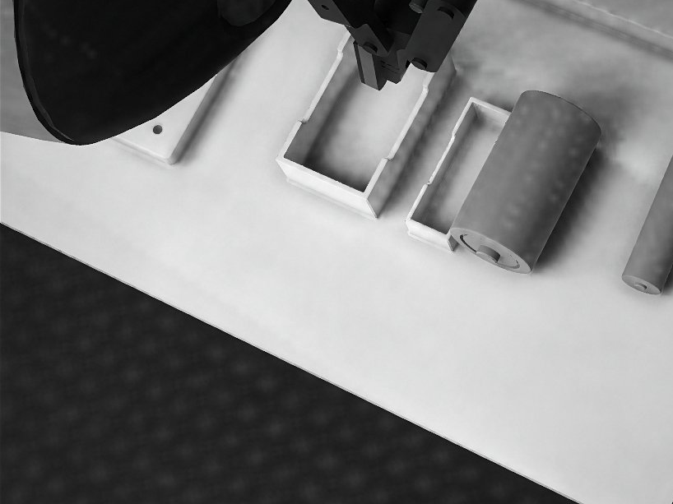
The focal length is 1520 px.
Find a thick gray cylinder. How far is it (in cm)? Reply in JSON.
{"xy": [556, 160], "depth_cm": 53.0}
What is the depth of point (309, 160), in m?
0.577
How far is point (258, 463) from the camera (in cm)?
55.4
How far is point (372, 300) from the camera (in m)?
0.558
